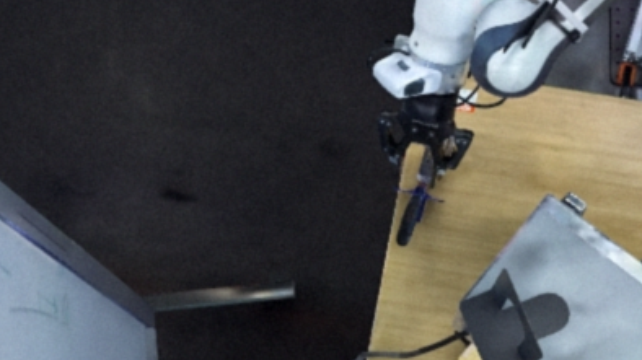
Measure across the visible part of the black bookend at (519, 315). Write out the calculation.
Actual size ~ 12.1 cm
Endpoints: (477, 349), (547, 293)
Size in the image = sqrt((547 - 477)**2 + (349 - 293)**2) = 90 px
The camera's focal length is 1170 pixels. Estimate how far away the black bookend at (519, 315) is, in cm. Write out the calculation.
Depth = focal length * actual size / size in the image = 1170 * 12.1 / 90 = 157.3 cm
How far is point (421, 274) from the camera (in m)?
1.832
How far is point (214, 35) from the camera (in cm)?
292.2
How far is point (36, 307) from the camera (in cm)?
178.9
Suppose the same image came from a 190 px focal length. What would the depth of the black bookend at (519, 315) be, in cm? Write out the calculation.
Depth = focal length * actual size / size in the image = 190 * 12.1 / 90 = 25.5 cm
